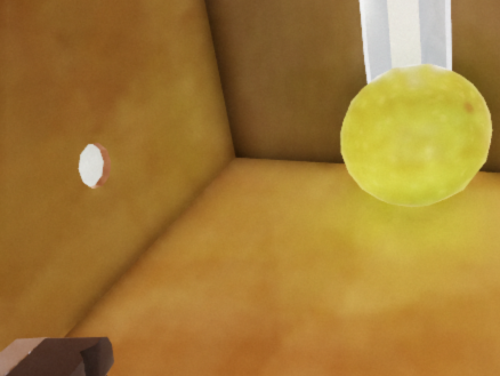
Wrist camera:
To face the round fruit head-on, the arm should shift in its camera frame up.
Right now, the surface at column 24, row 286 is 108 mm from the gripper tips.
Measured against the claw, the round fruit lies right.
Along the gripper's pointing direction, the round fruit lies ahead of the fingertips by 90 mm.
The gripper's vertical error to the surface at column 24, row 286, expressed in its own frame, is 11 mm down.
